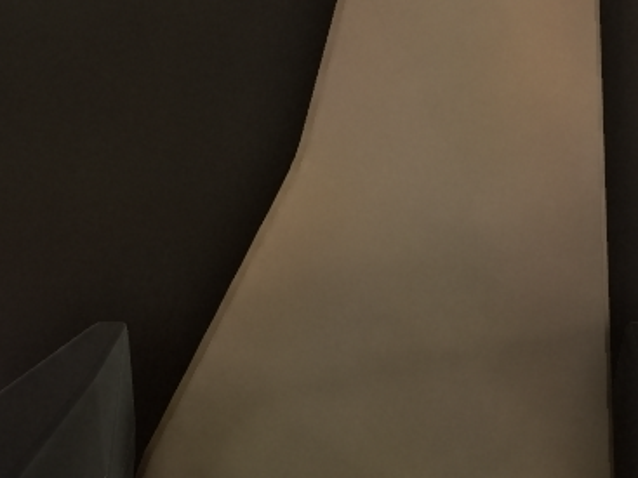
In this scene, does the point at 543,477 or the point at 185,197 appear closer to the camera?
the point at 543,477

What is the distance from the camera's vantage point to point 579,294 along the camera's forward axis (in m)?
0.10

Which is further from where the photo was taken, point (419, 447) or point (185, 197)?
point (185, 197)

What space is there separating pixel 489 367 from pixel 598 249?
1.5cm

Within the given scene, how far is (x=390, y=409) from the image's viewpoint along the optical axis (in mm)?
94

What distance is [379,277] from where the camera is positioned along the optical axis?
0.10m

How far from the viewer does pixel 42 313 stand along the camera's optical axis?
0.11m

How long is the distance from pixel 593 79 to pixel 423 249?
0.074 ft

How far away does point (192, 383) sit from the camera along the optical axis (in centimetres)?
9.3

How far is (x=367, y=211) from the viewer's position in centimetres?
9.5

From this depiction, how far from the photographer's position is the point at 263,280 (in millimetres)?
94

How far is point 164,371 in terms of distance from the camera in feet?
0.37

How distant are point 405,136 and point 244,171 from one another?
2.5 cm

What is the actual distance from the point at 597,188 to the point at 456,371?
0.069 ft

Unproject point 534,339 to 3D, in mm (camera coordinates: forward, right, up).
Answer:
(95, 19, -9)

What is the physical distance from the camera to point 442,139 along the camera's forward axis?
9.6 cm

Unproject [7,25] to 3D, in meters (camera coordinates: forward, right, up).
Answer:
(0.115, -0.035, 0.024)

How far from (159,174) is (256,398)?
3.2 cm

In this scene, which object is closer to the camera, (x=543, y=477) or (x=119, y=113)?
(x=543, y=477)

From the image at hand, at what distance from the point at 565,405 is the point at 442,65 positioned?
33 millimetres

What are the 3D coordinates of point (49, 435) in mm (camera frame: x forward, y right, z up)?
(64, -17, -12)
